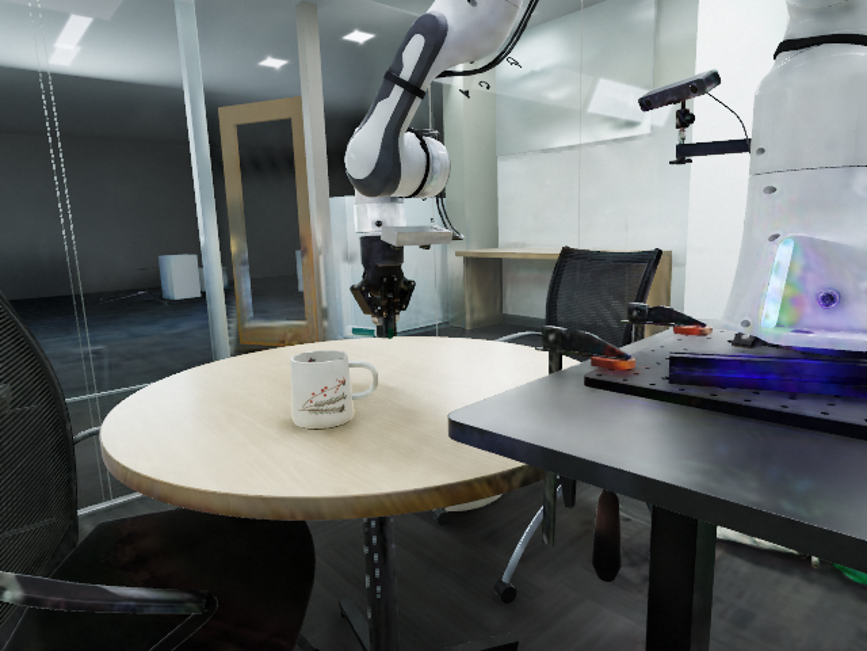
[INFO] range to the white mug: 842 mm
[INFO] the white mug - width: 132 mm
